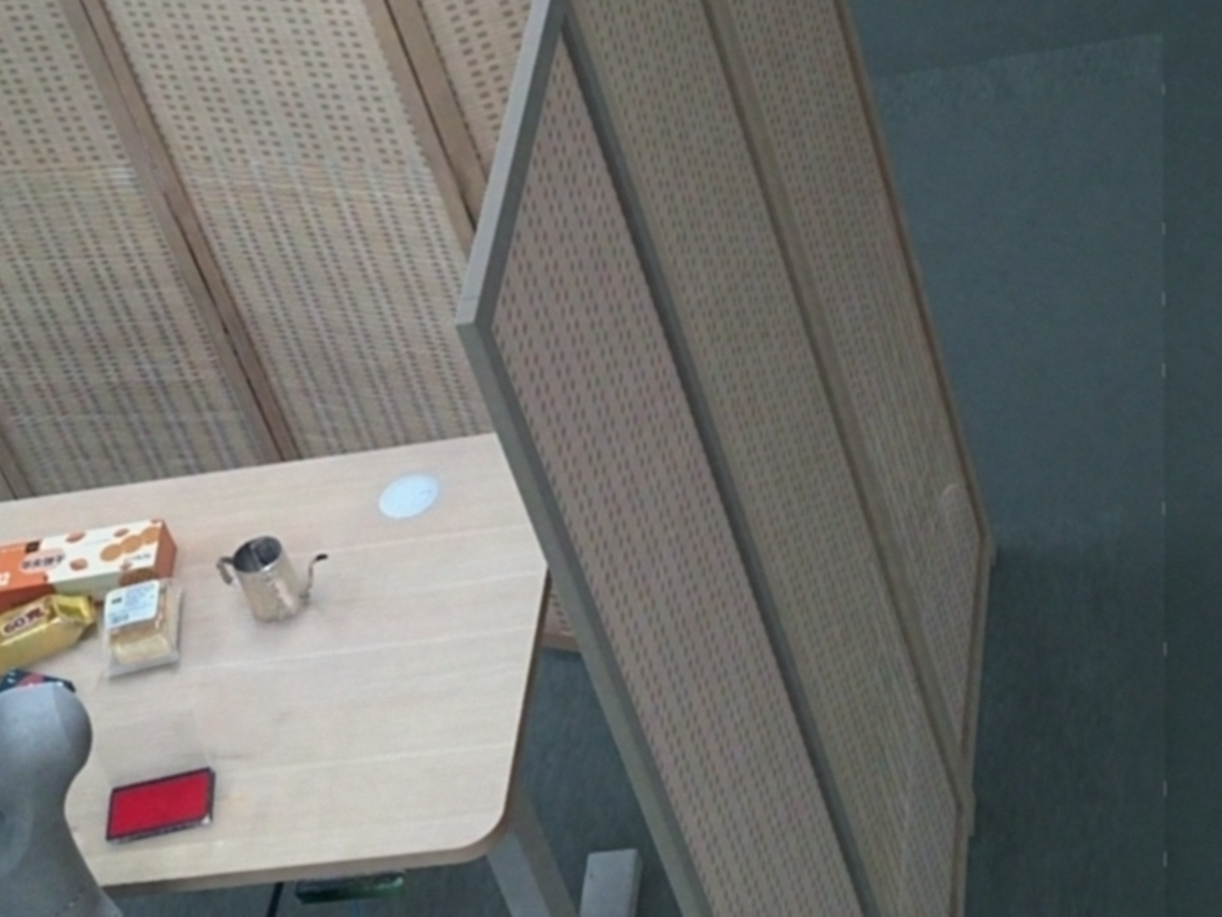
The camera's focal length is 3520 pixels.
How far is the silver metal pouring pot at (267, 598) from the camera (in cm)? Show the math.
Real size ≈ 11.7 cm
Edge pixels: (222, 556), (309, 595)
Apparent size = √((309 − 222)² + (595 − 556)²) = 95 px
Depth = focal length × real size / apparent size = 3520 × 11.7 / 95 = 433.5 cm
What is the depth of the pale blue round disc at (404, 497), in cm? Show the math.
Real size ≈ 7.8 cm
Edge pixels: (379, 506), (439, 486)
Apparent size = √((439 − 379)² + (506 − 486)²) = 63 px
Depth = focal length × real size / apparent size = 3520 × 7.8 / 63 = 435.8 cm
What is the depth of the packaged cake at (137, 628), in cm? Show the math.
Real size ≈ 8.6 cm
Edge pixels: (104, 628), (177, 628)
Apparent size = 177 − 104 = 73 px
Depth = focal length × real size / apparent size = 3520 × 8.6 / 73 = 414.7 cm
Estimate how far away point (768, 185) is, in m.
3.987
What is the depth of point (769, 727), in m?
3.654
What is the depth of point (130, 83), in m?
4.695
